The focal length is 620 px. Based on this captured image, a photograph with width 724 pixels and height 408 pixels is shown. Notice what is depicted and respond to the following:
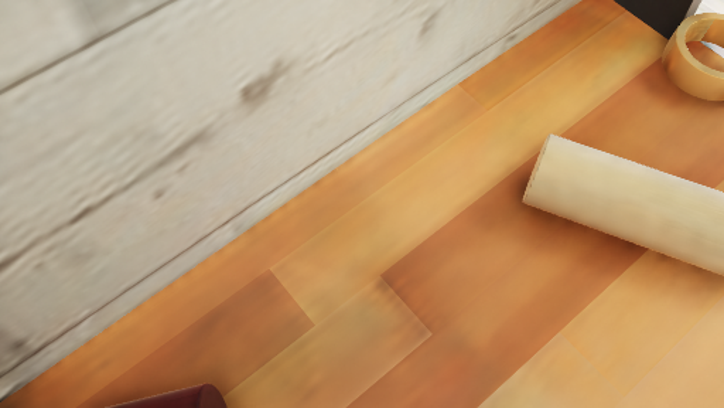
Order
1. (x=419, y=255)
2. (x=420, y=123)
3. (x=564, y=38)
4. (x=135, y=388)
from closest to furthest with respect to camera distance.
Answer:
(x=135, y=388) < (x=419, y=255) < (x=420, y=123) < (x=564, y=38)

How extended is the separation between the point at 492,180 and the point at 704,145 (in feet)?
0.318

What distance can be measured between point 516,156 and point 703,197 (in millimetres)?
74

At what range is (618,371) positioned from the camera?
224 millimetres

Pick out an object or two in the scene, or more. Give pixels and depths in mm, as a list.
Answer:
- tan ring (685, 70): 279 mm
- light wooden cylinder (555, 186): 233 mm

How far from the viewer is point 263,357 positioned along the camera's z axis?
226 mm

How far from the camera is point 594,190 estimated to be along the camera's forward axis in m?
0.230

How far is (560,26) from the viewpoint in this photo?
1.004ft

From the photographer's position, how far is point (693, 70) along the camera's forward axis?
275 millimetres

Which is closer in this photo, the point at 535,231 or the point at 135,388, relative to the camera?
the point at 135,388

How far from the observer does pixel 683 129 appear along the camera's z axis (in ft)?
0.907

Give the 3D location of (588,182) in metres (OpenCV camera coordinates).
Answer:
(0.084, -0.008, 0.230)

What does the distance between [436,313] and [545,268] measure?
4.8cm

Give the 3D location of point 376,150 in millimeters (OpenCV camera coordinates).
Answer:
(6, -23, 270)

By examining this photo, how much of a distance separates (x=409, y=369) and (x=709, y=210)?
0.122 m

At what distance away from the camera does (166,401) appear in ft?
0.638

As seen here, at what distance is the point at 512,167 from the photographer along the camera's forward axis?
266mm

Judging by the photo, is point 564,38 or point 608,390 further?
point 564,38
